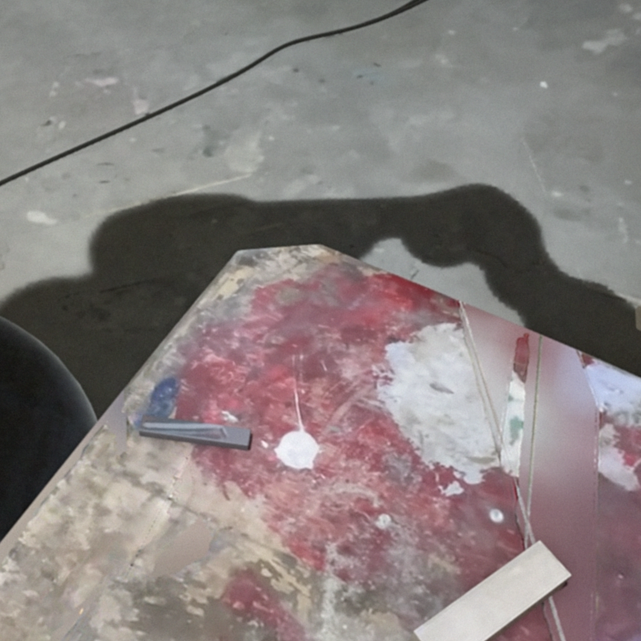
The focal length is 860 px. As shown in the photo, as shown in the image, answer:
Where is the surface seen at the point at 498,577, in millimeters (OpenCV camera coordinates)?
(88, 127, 423)

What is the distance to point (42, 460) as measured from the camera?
2.235ft

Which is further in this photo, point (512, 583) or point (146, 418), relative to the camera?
point (146, 418)

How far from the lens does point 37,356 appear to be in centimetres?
75.7

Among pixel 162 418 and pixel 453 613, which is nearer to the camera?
pixel 453 613

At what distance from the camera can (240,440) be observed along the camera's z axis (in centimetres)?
47.4

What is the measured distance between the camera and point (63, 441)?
0.703 meters

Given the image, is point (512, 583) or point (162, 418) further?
point (162, 418)

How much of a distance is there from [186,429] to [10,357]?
0.331m

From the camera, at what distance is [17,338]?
2.513ft

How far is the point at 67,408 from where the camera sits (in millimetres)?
727

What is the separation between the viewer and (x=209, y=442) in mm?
475

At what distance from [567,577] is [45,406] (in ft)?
1.509

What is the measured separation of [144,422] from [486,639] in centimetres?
21.3

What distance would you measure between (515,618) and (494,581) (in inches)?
0.77

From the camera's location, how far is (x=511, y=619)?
41.1 centimetres

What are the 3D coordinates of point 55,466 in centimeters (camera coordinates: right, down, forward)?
(-21.4, 11.7, 68.4)
